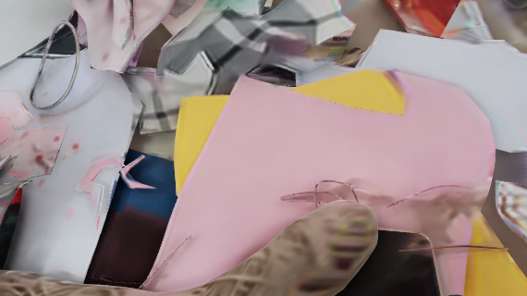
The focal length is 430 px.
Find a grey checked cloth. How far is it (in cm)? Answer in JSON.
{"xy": [223, 55], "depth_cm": 38.7}
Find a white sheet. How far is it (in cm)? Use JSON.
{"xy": [55, 205], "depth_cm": 33.6}
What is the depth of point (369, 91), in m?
0.387
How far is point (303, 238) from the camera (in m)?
0.256
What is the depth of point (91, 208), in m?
0.333
